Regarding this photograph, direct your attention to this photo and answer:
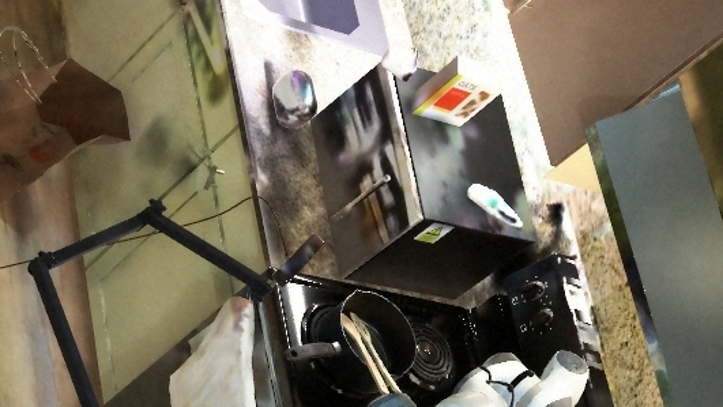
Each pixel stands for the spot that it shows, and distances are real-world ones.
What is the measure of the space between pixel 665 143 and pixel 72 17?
2068 millimetres

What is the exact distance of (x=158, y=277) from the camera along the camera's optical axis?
16.660 ft

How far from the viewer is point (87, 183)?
17.811ft

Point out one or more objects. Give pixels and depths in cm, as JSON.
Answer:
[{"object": "microwave", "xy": [384, 193], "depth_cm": 470.5}, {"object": "shiny rounded container", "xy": [290, 100], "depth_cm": 488.2}, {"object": "paper bag", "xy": [67, 116], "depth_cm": 542.3}, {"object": "dish towel", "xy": [210, 387], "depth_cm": 454.0}]

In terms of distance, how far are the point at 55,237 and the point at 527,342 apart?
4.666ft

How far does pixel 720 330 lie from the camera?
3943 millimetres

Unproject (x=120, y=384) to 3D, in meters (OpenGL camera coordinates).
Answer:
(-0.583, -0.438, -5.123)

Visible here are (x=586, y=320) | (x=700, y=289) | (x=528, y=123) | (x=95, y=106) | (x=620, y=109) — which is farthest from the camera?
(x=95, y=106)

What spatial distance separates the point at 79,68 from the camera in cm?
525.9

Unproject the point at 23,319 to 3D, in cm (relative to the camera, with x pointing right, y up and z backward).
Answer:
(-84.3, -28.9, -528.7)

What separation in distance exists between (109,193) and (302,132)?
632 mm

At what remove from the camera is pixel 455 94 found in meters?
4.74

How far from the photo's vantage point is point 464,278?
4903 mm

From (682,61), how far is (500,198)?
703 mm

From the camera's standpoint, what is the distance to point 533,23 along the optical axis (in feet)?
15.02

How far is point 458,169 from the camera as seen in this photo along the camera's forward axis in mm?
4771

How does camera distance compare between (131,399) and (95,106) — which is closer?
(131,399)

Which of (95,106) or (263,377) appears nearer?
(263,377)
